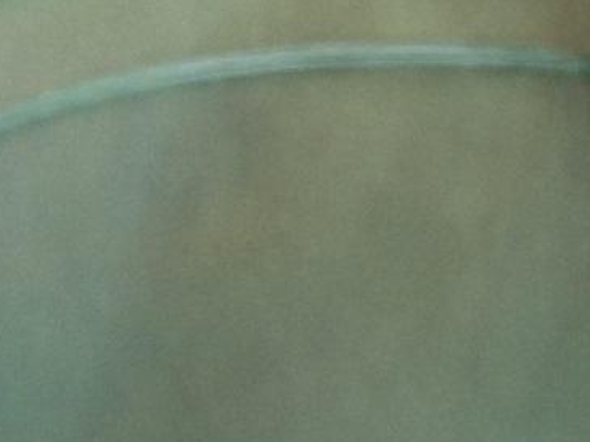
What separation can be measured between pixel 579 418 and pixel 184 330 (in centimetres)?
4.3

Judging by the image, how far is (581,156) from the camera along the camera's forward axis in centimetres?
14.5

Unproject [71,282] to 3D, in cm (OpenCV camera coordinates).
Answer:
(-2.5, 0.7, 15.1)

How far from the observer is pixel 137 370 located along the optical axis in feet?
0.468

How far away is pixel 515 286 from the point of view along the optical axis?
13.8cm

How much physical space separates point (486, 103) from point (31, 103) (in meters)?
0.056

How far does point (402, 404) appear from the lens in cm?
13.4

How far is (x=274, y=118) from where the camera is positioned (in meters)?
0.149

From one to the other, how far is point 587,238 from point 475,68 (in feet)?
0.078

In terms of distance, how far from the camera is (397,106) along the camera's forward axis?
5.78 inches

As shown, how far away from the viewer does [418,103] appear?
0.481ft

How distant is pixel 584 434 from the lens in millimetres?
133

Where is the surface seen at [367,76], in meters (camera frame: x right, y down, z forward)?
(0.008, -0.017, 0.149)

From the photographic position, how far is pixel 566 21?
14.9cm

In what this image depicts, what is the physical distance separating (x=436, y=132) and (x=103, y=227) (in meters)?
0.040

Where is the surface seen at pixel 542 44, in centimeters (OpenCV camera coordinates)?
(2.9, -2.1, 14.8)

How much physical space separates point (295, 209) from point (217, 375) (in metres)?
0.020
